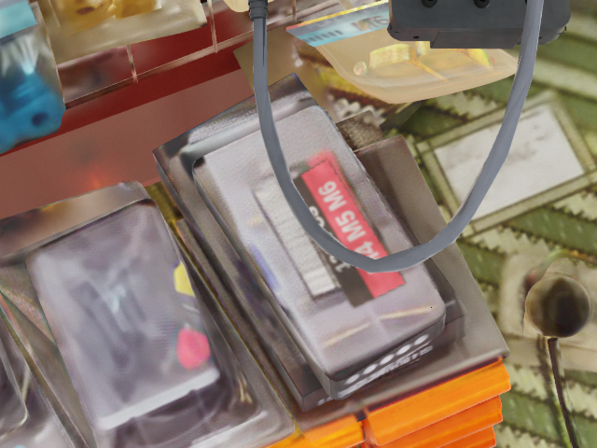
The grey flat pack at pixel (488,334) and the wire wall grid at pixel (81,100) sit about 293 millimeters from each other.
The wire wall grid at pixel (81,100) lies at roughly 922 millimeters from the camera.
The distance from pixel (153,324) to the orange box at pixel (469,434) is 173 millimeters.
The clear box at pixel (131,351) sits 704 millimeters from the camera.
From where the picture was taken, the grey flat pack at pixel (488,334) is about 752 millimeters away.
